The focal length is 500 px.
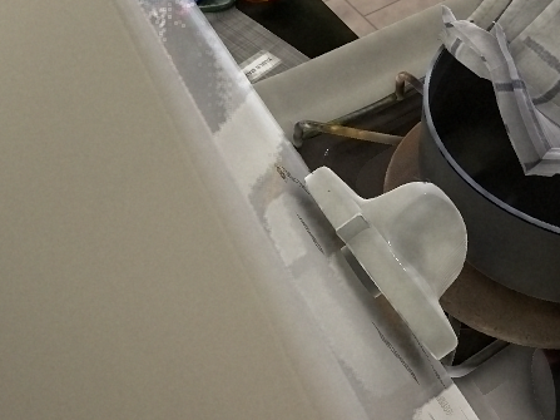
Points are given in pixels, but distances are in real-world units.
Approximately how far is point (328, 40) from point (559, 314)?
56.5 cm

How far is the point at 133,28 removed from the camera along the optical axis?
0.264ft

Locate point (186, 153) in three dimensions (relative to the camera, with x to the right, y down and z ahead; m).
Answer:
(-0.012, -0.007, 0.064)

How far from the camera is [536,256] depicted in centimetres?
22.2

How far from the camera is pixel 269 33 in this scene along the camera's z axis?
747 mm

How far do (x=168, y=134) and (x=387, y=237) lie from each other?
0.163ft

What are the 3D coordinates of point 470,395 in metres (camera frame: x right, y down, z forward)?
(0.113, 0.109, 0.295)

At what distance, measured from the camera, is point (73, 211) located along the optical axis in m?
0.070

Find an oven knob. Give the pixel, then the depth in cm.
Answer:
(419, 235), 10.5 cm

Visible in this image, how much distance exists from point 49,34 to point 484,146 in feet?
0.966

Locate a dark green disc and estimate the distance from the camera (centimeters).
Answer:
(208,4), 79.3 centimeters

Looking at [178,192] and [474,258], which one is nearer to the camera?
[178,192]

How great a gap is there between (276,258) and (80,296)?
2.5 cm

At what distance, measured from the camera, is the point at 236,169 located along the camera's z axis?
0.222ft

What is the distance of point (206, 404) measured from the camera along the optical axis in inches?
2.00

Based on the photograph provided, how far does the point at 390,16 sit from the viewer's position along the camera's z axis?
1846 mm

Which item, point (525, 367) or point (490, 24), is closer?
point (490, 24)

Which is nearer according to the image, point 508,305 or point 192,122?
point 192,122

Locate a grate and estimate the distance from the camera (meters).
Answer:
(416, 83), 0.385 meters

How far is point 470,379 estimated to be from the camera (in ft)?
0.982
